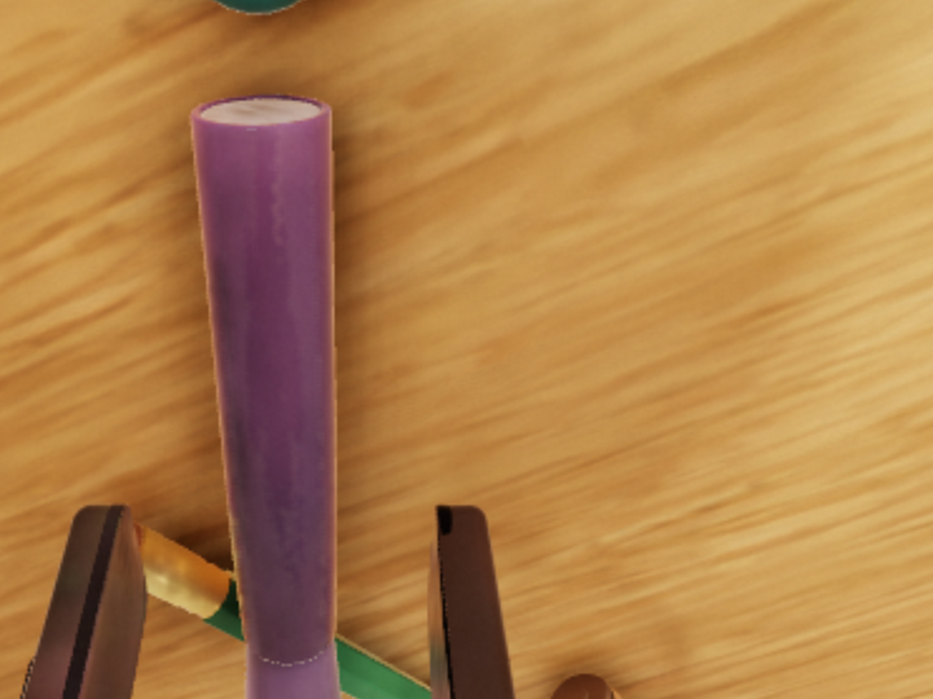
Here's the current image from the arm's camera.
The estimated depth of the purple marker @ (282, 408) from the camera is 0.13m.
